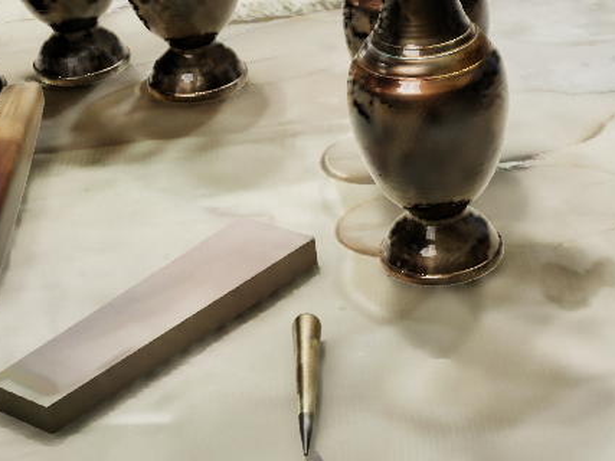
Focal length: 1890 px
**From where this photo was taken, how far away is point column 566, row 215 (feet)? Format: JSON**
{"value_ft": 4}

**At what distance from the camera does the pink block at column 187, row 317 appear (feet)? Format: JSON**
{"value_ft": 4}

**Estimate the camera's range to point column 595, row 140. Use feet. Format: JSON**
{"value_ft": 4}

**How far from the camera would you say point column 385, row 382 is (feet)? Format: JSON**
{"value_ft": 4}

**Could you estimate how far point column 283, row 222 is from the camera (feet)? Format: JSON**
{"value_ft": 4}

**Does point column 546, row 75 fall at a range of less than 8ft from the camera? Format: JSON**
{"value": true}

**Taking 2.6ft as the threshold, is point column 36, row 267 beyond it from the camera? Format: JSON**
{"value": true}

